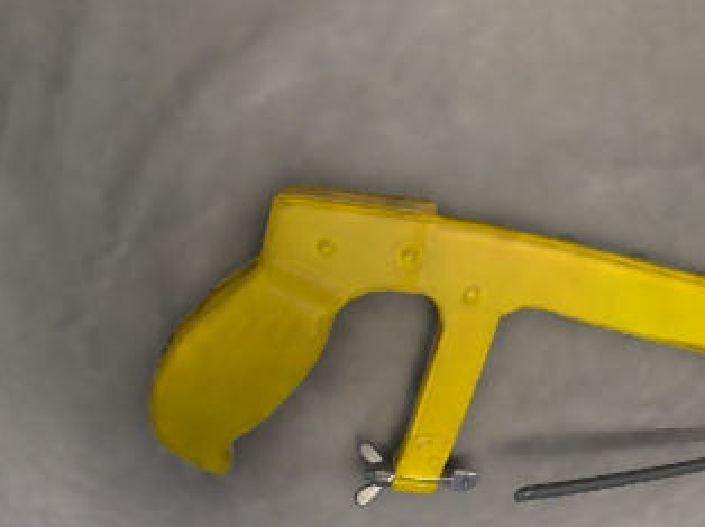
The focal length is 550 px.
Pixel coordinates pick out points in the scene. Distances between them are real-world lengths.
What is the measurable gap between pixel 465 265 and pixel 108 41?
0.428 ft

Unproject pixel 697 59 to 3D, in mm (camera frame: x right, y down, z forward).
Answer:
(114, -73, 154)

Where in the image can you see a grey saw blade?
(548, 492)

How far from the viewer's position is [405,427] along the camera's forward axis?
21.3 cm

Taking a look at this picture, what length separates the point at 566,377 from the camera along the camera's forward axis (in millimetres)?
206

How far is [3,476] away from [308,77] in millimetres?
234

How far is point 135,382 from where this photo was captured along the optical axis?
20.0 cm

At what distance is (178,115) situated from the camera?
0.525 feet

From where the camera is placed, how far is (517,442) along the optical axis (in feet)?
0.721

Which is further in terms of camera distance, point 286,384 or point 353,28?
point 286,384

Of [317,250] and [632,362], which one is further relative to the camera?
[632,362]

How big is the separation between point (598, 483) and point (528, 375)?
5.6cm

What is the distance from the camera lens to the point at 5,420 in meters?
0.207

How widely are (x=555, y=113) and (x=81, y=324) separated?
7.07 inches

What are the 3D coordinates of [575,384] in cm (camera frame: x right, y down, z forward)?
(9.1, 4.7, 20.8)

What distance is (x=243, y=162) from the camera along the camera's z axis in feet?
0.550

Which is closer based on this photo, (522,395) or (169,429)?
(169,429)

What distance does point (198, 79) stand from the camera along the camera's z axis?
0.156m
